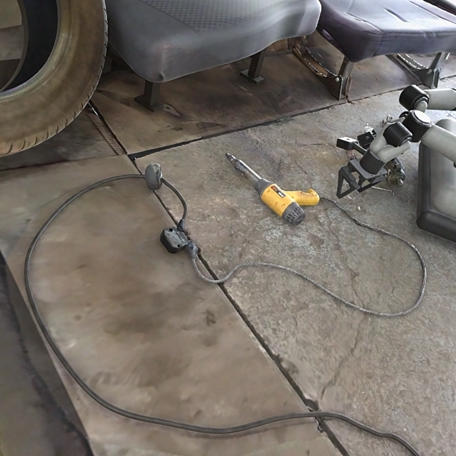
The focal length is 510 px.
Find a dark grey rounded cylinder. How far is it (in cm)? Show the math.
Pixel: (152, 170)
Endpoints: (153, 163), (153, 190)
Size in the image = 190 - 163 = 27 px
Physical size: about 6.8 cm
Depth = focal length * physical size / size in the image = 510 * 6.8 / 27 = 128.4 cm
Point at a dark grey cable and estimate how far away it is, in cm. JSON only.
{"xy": [26, 277], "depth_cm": 98.4}
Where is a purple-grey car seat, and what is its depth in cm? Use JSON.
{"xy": [392, 24], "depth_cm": 191.9}
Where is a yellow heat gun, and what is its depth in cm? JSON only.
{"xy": [284, 209], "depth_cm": 134.3}
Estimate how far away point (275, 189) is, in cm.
136.9
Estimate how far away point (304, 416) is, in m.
0.957
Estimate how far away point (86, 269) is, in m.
1.057
